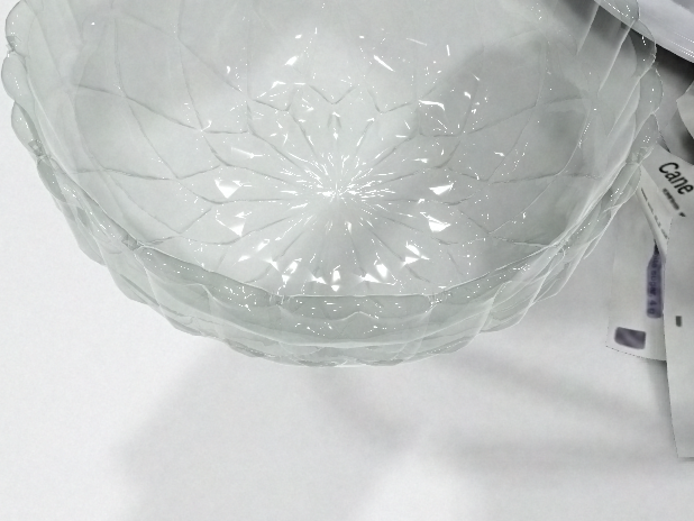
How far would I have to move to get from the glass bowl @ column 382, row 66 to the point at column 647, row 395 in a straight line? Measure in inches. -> 4.2 inches.
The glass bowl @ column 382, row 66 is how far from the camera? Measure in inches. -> 8.8 inches.
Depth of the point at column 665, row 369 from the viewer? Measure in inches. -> 7.5 inches.
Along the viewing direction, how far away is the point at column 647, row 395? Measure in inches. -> 7.3 inches.
